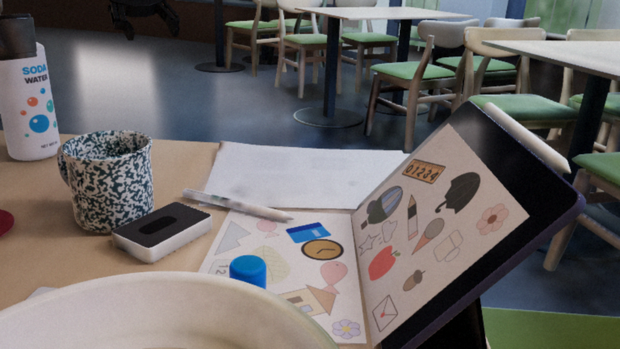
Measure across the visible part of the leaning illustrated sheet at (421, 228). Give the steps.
Real span ~ 15.3 cm
Opposite edges: (361, 281), (489, 169)
Span in the image = sqrt((489 - 361)**2 + (281 - 169)**2) = 170 px
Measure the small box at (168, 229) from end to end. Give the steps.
Real span ~ 9.4 cm
Opposite edges: (122, 251), (205, 212)
Span in the image = sqrt((205 - 122)**2 + (251 - 212)**2) = 92 px
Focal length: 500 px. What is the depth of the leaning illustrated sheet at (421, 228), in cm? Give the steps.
Depth = focal length * real span / span in the image = 500 * 15.3 / 170 = 45.0 cm
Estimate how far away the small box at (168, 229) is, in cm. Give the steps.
Depth = focal length * real span / span in the image = 500 * 9.4 / 92 = 51.1 cm
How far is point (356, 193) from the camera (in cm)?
64.2
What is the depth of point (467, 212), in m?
0.40
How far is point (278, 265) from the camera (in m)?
0.48
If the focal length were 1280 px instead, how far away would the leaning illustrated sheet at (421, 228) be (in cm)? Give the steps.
Depth = focal length * real span / span in the image = 1280 * 15.3 / 170 = 115.2 cm
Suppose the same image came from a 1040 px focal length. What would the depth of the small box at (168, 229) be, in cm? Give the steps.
Depth = focal length * real span / span in the image = 1040 * 9.4 / 92 = 106.3 cm
